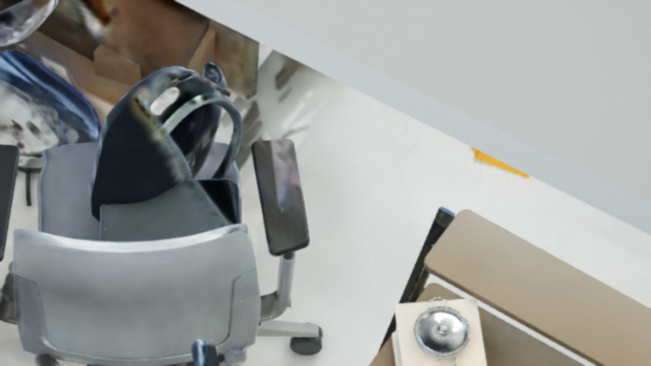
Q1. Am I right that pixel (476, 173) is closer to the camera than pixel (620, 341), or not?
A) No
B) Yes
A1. A

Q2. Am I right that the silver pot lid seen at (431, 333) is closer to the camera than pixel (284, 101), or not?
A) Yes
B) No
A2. A

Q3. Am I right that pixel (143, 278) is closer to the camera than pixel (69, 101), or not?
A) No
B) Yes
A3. B

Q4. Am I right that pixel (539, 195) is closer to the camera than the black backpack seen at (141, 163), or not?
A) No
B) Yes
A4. A

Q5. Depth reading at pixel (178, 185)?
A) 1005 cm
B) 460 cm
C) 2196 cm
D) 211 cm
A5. B

